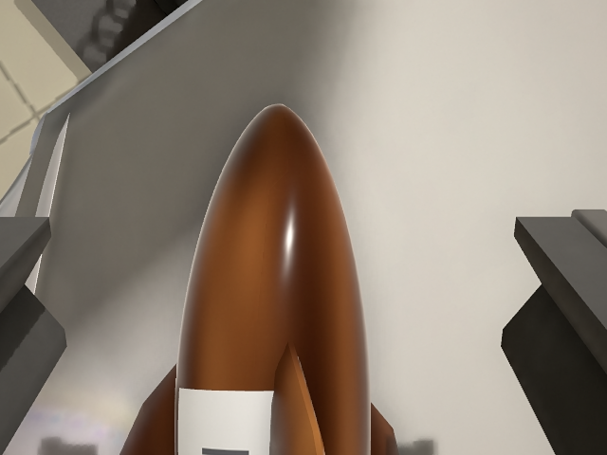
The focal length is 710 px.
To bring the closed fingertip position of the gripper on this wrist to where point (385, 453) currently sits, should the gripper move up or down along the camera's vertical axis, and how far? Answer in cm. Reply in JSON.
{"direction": "down", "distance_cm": 4.3}

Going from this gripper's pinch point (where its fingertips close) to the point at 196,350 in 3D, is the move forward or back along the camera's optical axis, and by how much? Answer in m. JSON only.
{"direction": "forward", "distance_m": 0.025}

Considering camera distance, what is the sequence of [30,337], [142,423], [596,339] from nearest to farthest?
[596,339] < [30,337] < [142,423]

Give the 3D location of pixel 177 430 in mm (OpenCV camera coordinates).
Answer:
(-23, 37, 128)

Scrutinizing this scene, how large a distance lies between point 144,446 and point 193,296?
0.038 m

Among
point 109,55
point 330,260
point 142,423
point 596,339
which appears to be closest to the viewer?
point 596,339

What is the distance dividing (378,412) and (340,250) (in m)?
0.043

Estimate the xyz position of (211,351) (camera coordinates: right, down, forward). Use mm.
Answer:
(-16, 22, 123)

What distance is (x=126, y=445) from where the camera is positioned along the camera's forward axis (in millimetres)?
150

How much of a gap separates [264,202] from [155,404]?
5.1 centimetres

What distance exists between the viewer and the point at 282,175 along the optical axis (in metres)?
0.130

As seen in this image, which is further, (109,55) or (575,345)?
(109,55)

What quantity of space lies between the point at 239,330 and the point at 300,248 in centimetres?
1.8

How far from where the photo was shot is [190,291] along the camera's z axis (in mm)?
133

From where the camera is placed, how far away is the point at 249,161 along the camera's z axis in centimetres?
13.4

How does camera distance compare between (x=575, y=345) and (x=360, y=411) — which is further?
(x=360, y=411)

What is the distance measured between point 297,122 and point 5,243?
6.8cm

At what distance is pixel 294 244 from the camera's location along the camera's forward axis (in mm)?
125

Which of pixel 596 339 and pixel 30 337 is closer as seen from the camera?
pixel 596 339

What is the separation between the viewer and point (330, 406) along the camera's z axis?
0.122 m

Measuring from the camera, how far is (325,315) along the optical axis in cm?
12.4

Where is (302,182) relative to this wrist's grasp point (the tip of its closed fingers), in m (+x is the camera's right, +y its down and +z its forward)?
(0.002, -0.013, 0.029)

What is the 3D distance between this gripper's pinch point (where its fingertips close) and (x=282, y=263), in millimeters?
23

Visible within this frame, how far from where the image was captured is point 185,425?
124 mm

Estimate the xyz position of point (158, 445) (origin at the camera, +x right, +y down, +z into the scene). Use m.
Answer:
(-0.029, 0.044, 0.143)

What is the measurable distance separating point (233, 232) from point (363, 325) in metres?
0.030

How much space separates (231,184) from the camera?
135 millimetres
